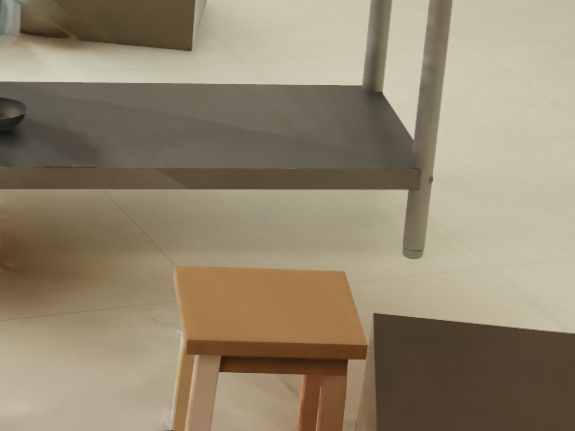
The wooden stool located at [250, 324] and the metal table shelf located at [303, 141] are 1.10 meters apart.
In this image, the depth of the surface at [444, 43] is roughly 4.89 meters.
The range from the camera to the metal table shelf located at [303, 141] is 5.07 meters.
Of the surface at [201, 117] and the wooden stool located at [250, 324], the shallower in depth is the wooden stool located at [250, 324].
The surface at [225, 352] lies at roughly 3.96 meters from the camera.
